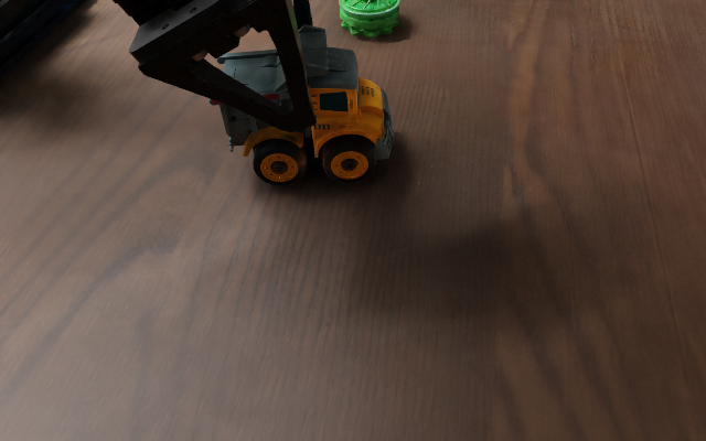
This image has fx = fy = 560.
Of the spot at <66, 408> and the spot at <581, 121>, which lies nearer to the camera? Answer: spot at <66, 408>
So is the spot at <195, 185> further from the camera than 52 cm, would you say? Answer: no
Range to the spot at <614, 301> in centimeters? Answer: 28.3
how far away is the spot at <287, 66> from the camera in this shot
Measure in centimeters. Answer: 24.1
How far is the spot at <41, 340> away from the spot at <614, 301> in centimeters? Answer: 28.9
Length of the straight line joining the spot at <287, 66> and the spot at <66, 408> in centimeters? Answer: 18.3
How far from the camera would you say the spot at <41, 340> is in centimeters? Answer: 27.7
